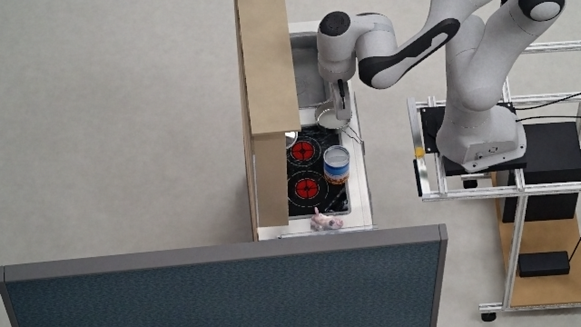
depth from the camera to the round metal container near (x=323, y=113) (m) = 4.8
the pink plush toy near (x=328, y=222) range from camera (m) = 4.6
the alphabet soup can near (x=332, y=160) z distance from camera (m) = 4.7
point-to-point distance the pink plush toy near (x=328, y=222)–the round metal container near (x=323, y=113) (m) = 0.3
